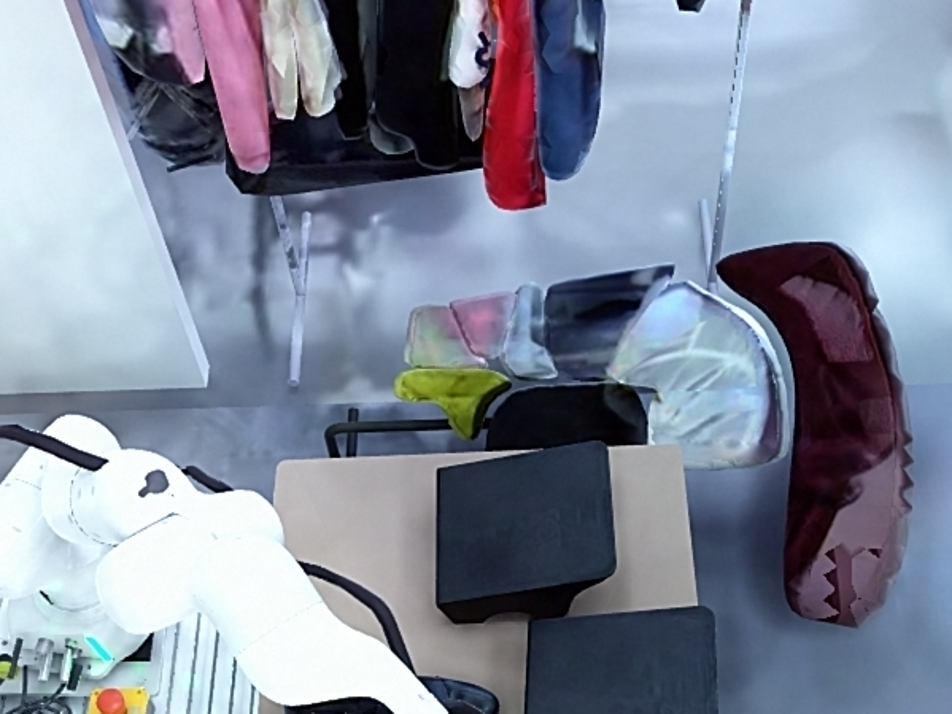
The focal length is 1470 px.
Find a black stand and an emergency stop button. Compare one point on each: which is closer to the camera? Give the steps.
Black stand: at (658, 697), depth ≈ 184.3 cm
Emergency stop button: at (129, 710), depth ≈ 204.2 cm
Comparison: 184.3 < 204.2
Answer: black stand
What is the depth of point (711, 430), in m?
2.485
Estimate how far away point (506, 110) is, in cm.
240.8
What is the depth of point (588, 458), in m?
2.026
